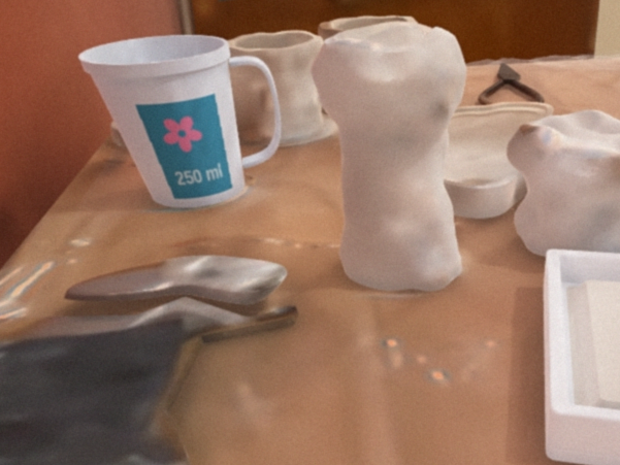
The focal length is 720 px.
1. how far the white plastic mug at (160, 98) from the white lumpy container at (606, 165)
I need it in cm.
roughly 23.1 cm
2. how far the off-white hourglass-shaped vase at (403, 140) from the dark pliers at (511, 75)
I need it in cm.
roughly 39.2 cm
3. how far the surface at (600, 342) from the surface at (268, 98)
I need it in cm.
roughly 32.2 cm
4. how far the surface at (147, 445) from the surface at (384, 192)
I need it in cm.
roughly 14.1 cm
5. how far the surface at (194, 124) from the surface at (201, 193)
I need it in cm.
roughly 4.2 cm
6. Check the photo: how much farther is the dark pliers at (511, 75) than the off-white hourglass-shaped vase at (403, 140)? I need it in cm.
roughly 34.9 cm
7. which one closer to camera, the white lumpy container at (606, 165) or the white plastic mug at (160, 98)?
the white lumpy container
8. Going by depth from the camera, is the surface at (268, 98) the nearer one relative to the surface at (147, 445)? Answer yes or no.
no
